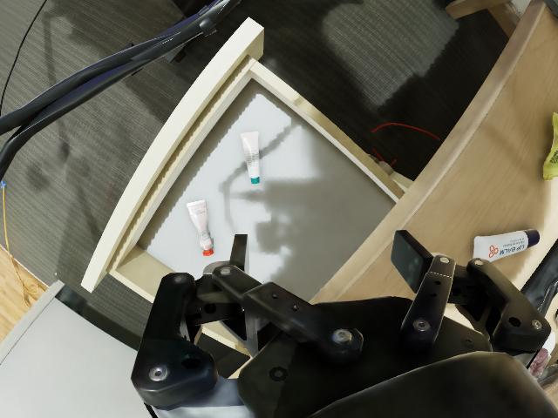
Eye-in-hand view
Taking depth into account, what's the distance between the spot at pixel (98, 326) and the small tube at (504, 242)?
Options: 53.6 cm | 140.3 cm | 86.8 cm
=> 140.3 cm
What's nearer the camera in this picture, the spot at pixel (444, 85) or the spot at pixel (146, 52)?
Options: the spot at pixel (146, 52) | the spot at pixel (444, 85)
=> the spot at pixel (146, 52)
Which is the closer of the two, the spot at pixel (185, 176) or the spot at pixel (147, 326)?
Options: the spot at pixel (185, 176) | the spot at pixel (147, 326)
=> the spot at pixel (147, 326)
